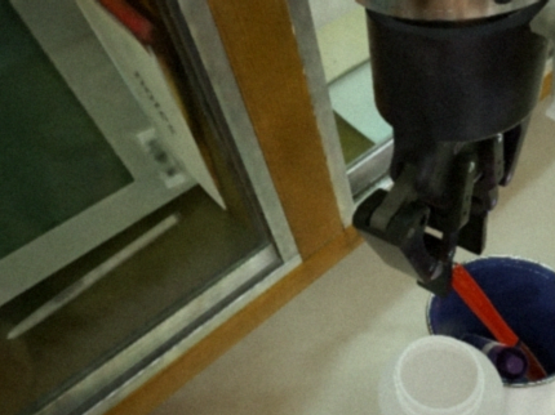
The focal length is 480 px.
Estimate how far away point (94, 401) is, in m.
0.281
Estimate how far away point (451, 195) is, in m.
0.244
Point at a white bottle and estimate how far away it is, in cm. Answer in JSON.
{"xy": [433, 398], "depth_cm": 26.9}
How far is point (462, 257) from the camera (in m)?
0.449
